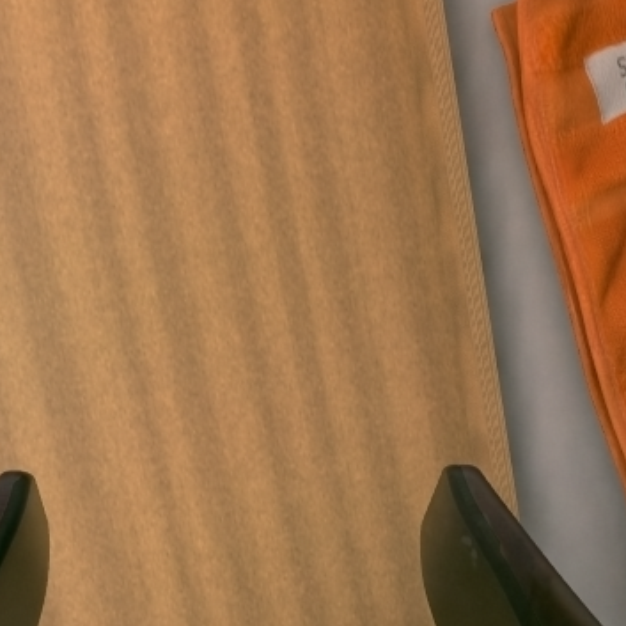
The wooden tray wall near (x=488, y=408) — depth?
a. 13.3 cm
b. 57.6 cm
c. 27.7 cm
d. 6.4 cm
c. 27.7 cm
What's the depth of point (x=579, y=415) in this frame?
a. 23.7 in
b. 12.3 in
b. 12.3 in
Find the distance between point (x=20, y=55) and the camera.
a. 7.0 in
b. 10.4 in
b. 10.4 in
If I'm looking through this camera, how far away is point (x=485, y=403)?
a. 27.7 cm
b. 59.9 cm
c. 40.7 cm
a. 27.7 cm
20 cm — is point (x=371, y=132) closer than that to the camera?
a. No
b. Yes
a. No
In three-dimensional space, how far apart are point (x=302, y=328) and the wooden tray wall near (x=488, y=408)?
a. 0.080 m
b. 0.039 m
a. 0.080 m
